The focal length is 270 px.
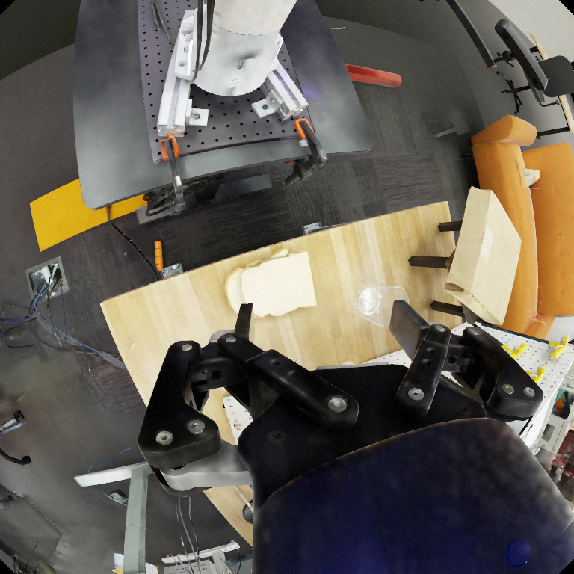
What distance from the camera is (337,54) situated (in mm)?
487

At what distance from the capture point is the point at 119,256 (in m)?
1.044

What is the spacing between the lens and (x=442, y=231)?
2.206ft

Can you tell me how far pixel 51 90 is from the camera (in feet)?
2.481

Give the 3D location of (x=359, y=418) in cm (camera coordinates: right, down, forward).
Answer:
(2.2, 4.0, 7.4)

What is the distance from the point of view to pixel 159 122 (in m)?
0.338

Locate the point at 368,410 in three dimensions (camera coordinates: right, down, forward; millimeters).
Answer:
(26, 39, 76)

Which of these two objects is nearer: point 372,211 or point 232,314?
point 232,314

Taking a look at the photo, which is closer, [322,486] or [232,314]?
[322,486]

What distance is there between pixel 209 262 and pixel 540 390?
1.220 m

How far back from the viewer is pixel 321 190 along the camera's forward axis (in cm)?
134.0

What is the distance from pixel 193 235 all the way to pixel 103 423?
1085mm

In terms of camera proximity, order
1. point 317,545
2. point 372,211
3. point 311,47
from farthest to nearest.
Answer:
point 372,211 > point 311,47 > point 317,545

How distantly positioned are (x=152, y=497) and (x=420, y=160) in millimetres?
2805

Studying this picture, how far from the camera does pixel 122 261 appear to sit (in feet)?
3.450

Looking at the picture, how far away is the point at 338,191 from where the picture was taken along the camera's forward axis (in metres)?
1.373

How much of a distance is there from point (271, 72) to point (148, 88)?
0.227 m
